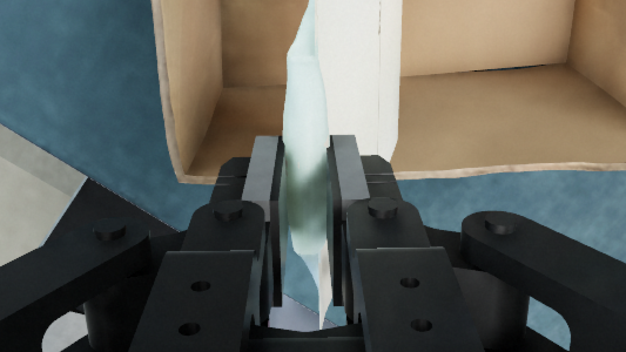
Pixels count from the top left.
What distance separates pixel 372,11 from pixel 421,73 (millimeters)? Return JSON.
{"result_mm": 255}
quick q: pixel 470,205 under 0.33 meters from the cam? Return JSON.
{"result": false}
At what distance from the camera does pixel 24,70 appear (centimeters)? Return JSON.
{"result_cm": 46.2}
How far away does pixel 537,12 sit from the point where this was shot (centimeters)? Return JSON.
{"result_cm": 44.6}
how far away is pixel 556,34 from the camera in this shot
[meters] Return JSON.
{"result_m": 0.452}
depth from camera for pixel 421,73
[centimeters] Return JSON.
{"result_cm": 46.1}
